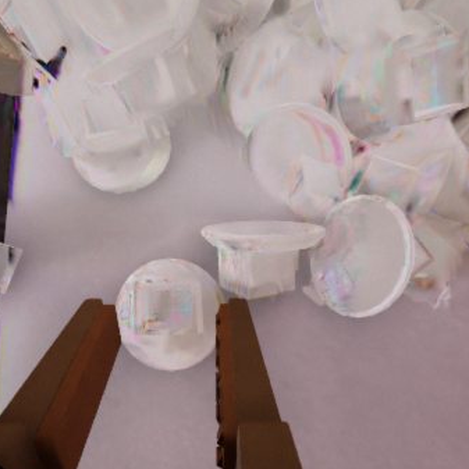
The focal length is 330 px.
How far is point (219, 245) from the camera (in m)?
0.084
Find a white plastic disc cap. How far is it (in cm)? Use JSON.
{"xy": [142, 164], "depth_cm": 10.6}
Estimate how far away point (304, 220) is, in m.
0.106
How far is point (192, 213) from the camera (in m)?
0.108
